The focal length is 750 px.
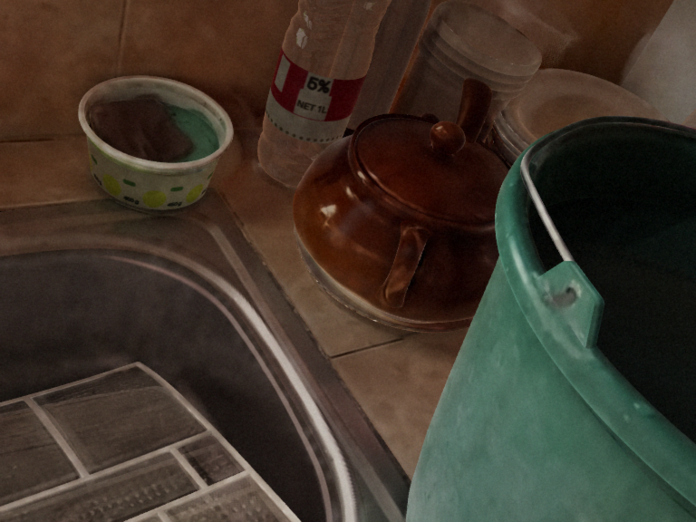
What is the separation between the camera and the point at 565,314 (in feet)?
0.89

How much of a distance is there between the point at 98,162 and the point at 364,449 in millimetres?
326

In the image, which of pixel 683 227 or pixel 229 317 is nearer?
pixel 683 227

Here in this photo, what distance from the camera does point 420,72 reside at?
773 millimetres

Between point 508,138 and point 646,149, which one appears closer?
point 646,149

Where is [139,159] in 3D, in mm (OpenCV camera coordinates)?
(-168, -81, 601)

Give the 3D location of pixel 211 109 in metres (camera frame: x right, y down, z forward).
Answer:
(-0.126, -0.141, 0.692)

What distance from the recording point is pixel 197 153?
676mm

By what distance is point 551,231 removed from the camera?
0.954ft

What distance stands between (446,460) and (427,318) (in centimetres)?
21.5

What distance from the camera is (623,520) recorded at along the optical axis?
27.7cm

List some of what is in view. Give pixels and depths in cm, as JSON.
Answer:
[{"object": "brown kitchenware", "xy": [472, 105], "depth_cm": 67.9}, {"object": "brown ceramic pot", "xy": [399, 242], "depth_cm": 57.2}, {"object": "white tub", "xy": [185, 100], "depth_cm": 70.0}, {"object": "brown cookware", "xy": [409, 164], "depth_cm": 59.3}]

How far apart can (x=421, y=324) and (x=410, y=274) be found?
9.0cm

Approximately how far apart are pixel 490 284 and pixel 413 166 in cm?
24.1

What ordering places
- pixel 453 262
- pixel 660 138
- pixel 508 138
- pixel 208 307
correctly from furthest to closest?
pixel 508 138, pixel 208 307, pixel 453 262, pixel 660 138

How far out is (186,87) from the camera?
0.69 metres

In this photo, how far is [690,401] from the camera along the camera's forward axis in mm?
327

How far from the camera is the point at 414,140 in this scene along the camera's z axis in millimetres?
619
